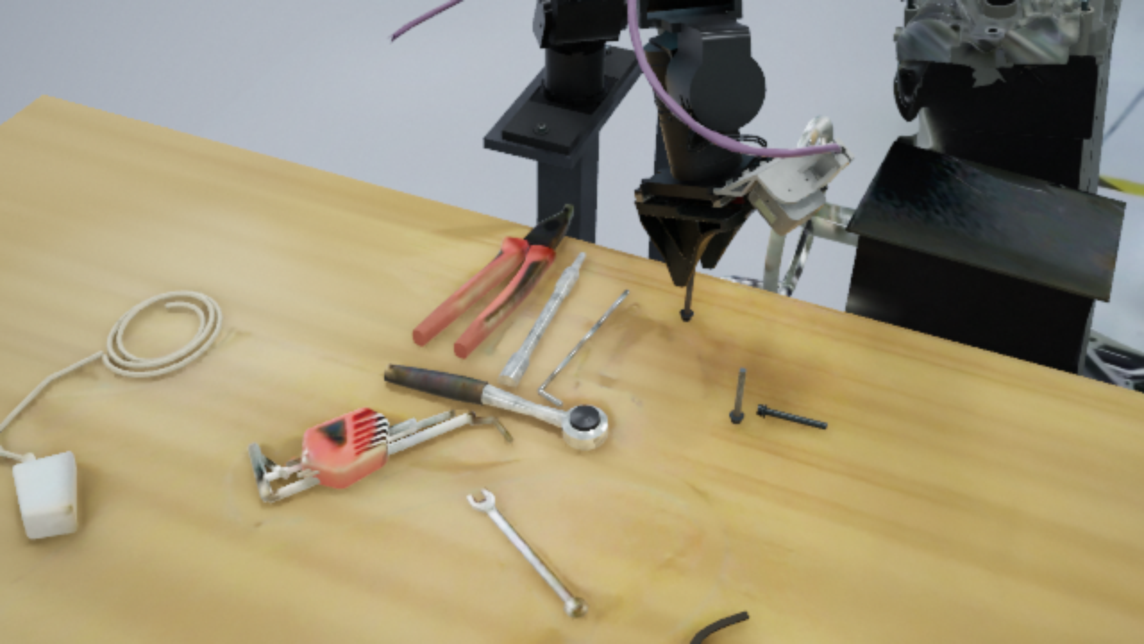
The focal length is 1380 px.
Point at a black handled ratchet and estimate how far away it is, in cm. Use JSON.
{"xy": [578, 421], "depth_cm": 106.2}
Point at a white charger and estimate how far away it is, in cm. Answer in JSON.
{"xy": [50, 510], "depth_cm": 97.8}
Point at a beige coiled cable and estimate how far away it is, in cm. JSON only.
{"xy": [140, 306], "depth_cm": 117.6}
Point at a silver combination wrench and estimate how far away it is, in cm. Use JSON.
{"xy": [540, 566], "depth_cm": 97.5}
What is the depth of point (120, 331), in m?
1.153
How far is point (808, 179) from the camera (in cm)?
101.5
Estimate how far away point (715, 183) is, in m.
1.046
